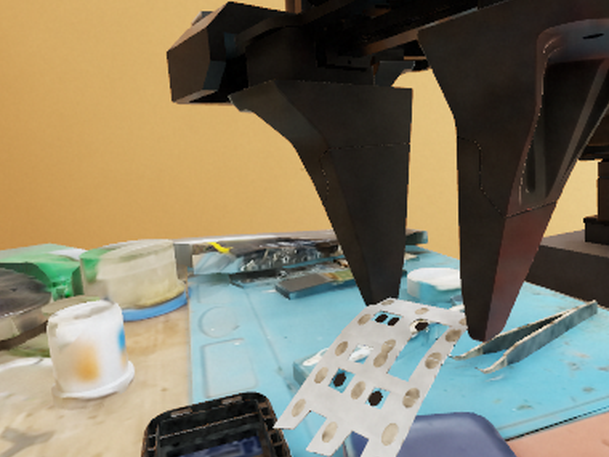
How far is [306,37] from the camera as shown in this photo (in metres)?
0.12

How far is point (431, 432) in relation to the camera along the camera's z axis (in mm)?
147

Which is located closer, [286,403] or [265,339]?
[286,403]

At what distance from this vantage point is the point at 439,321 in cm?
11.2

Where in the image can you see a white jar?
(77, 350)

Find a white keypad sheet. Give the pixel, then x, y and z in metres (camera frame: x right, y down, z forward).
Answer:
[404,396], at (0.022, 0.036, 0.096)

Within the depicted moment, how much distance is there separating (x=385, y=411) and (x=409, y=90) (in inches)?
4.02

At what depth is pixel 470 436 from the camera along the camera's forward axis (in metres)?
0.14

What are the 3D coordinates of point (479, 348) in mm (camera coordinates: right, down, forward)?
(83, 56, 205)

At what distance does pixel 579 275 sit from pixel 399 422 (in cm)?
38.5

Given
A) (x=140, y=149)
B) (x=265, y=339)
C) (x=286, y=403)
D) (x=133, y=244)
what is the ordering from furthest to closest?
1. (x=140, y=149)
2. (x=133, y=244)
3. (x=265, y=339)
4. (x=286, y=403)

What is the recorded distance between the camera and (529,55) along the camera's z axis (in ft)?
0.22

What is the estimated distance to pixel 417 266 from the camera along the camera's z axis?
37.0cm

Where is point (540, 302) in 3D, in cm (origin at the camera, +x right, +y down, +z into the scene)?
(14.7, 4.5, 26.8)

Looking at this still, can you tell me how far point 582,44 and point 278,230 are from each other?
811mm

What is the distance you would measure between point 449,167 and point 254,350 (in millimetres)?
878

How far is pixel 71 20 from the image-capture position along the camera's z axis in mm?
704

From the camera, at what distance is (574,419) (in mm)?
158

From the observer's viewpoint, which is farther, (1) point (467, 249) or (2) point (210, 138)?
(2) point (210, 138)
